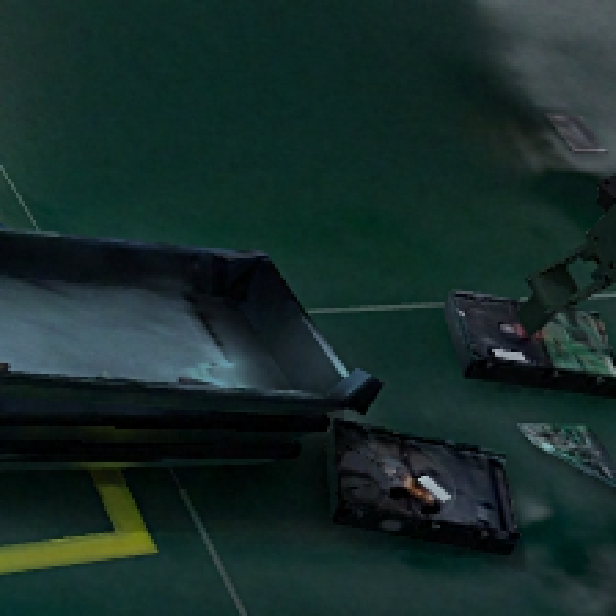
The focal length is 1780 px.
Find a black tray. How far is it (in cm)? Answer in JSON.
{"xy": [23, 273], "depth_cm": 144.2}
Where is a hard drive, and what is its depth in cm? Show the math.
Position in the image: (578, 361)
Edges: (448, 332), (612, 356)
Apparent size = √((612 - 448)² + (356 - 332)²) = 166 px
Real size ≈ 14.8 cm
Distance = focal length · real size / apparent size = 1780 · 14.8 / 166 = 158.7 cm
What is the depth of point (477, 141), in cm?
191.9
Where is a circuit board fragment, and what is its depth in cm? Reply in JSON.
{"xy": [576, 441], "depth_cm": 152.5}
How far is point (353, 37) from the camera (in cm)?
205.2
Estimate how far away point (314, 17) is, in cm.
207.0
